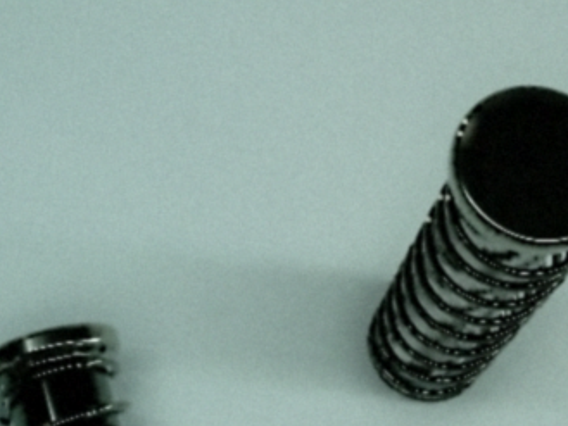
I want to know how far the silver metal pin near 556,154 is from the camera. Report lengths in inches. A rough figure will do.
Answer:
6 inches
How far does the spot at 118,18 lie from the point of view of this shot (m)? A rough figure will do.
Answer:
0.21 metres
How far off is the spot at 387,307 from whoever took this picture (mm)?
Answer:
180 millimetres
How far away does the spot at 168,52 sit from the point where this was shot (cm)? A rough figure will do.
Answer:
21 centimetres
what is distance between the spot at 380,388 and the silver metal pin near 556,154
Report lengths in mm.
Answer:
60 millimetres
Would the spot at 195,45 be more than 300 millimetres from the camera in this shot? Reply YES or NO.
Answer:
NO
